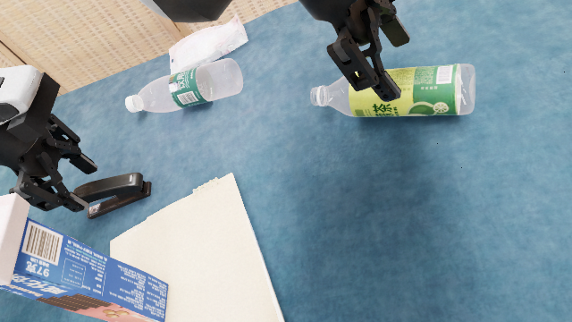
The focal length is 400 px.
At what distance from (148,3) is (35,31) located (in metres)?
1.102

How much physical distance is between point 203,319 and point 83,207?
0.252m

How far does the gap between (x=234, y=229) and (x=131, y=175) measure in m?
0.205

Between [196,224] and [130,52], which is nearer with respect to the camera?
[196,224]

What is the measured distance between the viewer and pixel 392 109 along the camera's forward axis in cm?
51.3

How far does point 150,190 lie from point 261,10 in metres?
0.679

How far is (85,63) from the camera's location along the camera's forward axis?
4.029 ft

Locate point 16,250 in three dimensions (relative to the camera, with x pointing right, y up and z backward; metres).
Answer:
(-0.236, -0.079, -0.352)

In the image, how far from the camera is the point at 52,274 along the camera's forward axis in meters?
0.380

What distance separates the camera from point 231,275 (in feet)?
1.627

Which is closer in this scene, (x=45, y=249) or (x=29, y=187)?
(x=45, y=249)

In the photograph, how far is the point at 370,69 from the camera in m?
0.397

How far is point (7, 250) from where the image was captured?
0.343 metres

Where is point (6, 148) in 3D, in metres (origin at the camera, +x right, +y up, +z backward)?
(-0.337, 0.016, -0.485)

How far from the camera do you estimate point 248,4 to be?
110.1 cm

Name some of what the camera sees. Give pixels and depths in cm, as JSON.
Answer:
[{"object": "clear water bottle", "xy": [176, 92], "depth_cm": 68.8}, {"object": "black stapler", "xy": [128, 186], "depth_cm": 61.5}]

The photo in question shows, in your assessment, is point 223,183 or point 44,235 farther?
point 223,183

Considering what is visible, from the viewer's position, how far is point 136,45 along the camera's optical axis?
118.1 cm
